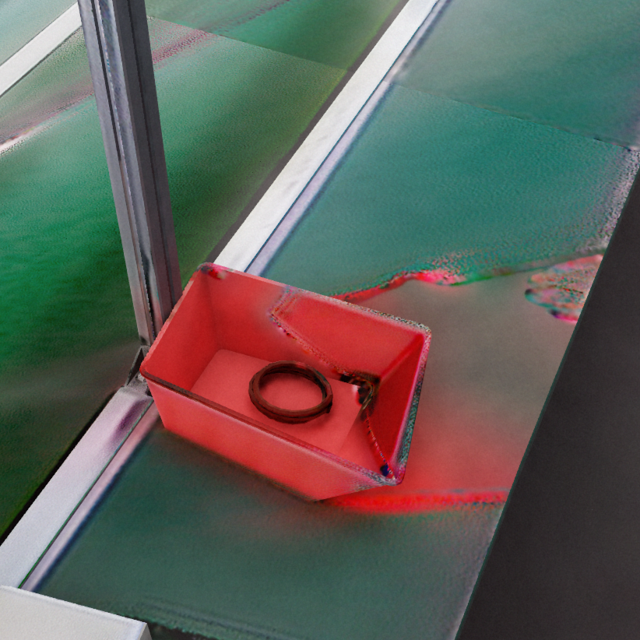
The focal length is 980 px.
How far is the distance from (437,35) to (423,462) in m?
0.712

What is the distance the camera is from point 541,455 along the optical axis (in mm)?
1809

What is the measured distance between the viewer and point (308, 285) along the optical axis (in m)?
1.071

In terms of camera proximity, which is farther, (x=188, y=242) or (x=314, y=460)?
(x=188, y=242)

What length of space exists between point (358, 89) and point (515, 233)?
320 mm

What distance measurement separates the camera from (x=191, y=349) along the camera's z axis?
0.973m

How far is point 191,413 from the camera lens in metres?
0.903

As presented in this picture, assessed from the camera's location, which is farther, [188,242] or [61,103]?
[61,103]

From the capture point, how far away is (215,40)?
1375 mm

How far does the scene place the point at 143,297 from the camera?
3.054ft

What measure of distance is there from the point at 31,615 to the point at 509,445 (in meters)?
0.443

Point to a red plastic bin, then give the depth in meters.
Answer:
(287, 400), 0.969 meters

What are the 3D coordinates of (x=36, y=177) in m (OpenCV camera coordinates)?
(-0.338, -0.170, 1.187)

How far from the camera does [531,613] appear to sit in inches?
63.69

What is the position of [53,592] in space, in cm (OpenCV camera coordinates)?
(-22.2, 22.7, 84.9)

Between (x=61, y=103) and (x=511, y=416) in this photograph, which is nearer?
(x=511, y=416)

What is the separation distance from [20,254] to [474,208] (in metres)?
0.519

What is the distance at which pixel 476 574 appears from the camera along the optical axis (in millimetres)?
853
